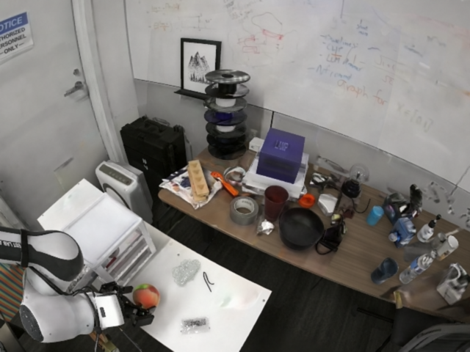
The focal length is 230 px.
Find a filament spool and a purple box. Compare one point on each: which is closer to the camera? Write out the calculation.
Filament spool: at (220, 133), depth ≈ 109.4 cm
Purple box: at (281, 157), depth ≈ 79.5 cm
Compare the depths: 79.5 < 109.4
Answer: purple box
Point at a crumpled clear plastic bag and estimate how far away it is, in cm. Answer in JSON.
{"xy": [188, 272], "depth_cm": 63.1}
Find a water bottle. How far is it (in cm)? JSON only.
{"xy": [414, 269], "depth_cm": 61.8}
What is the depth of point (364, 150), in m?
1.05
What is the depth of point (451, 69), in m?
0.59
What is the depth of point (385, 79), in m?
0.79
